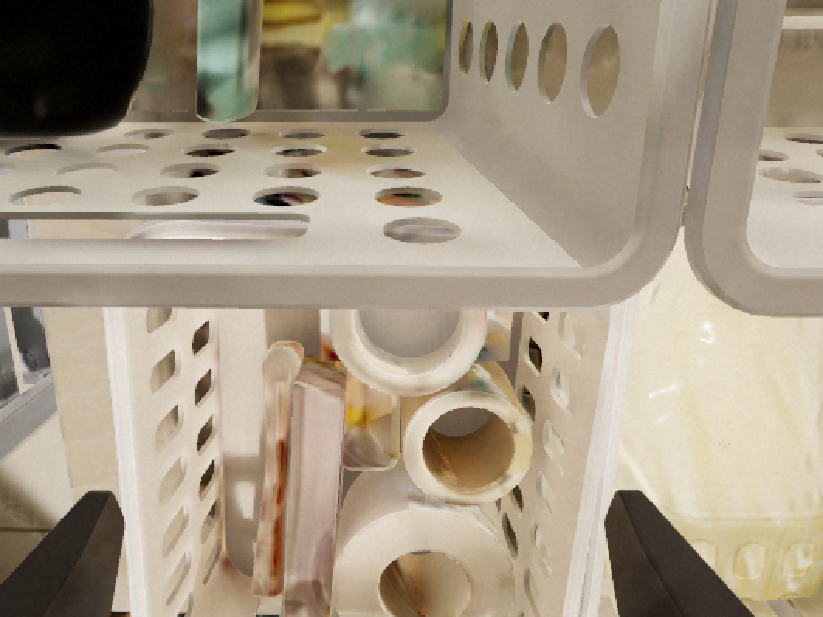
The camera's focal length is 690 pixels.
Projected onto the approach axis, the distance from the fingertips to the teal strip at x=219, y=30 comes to 0.111 m.
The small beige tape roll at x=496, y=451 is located 0.113 m from the end effector's fingertips.
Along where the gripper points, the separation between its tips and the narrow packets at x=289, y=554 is 0.054 m.
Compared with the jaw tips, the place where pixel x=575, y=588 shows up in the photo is lower.
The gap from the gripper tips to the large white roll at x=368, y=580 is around 0.111 m.
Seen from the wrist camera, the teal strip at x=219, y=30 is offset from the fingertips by 0.037 m left.
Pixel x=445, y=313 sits 0.107 m from the gripper's fingertips.
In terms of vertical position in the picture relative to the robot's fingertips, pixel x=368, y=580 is further down.
